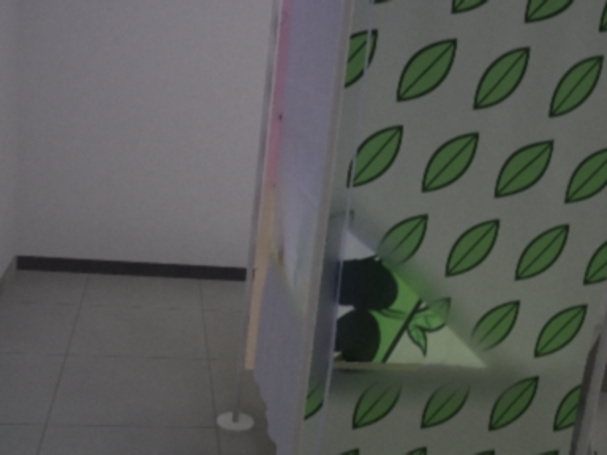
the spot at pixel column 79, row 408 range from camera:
3.0 meters
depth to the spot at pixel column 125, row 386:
3.2 meters
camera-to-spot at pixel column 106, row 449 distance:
2.7 meters
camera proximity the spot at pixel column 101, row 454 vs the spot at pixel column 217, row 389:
the spot at pixel column 101, row 454
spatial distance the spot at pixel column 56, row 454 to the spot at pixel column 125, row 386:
0.6 meters
